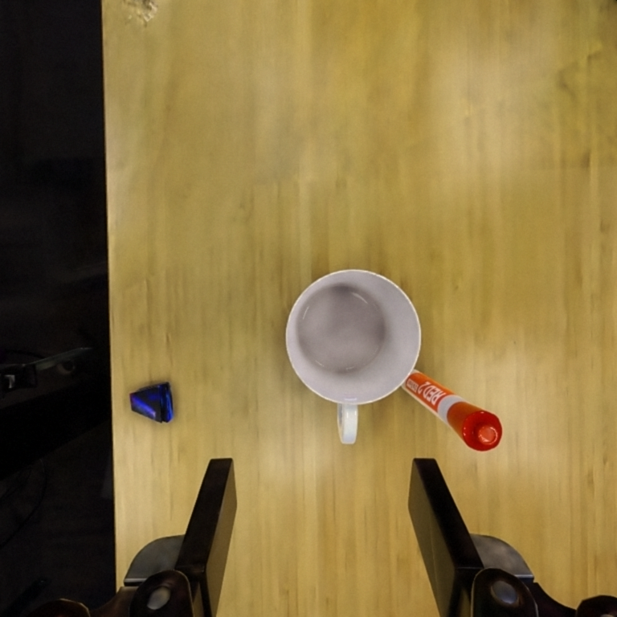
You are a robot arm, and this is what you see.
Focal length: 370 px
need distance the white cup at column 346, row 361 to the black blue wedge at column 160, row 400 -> about 13.9 cm
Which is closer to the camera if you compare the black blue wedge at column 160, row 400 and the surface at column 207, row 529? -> the surface at column 207, row 529
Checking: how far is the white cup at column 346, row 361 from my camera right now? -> about 27.0 cm
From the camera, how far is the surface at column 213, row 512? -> about 9.9 cm
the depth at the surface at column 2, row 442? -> about 48.6 cm
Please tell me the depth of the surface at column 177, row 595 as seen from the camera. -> about 7.6 cm
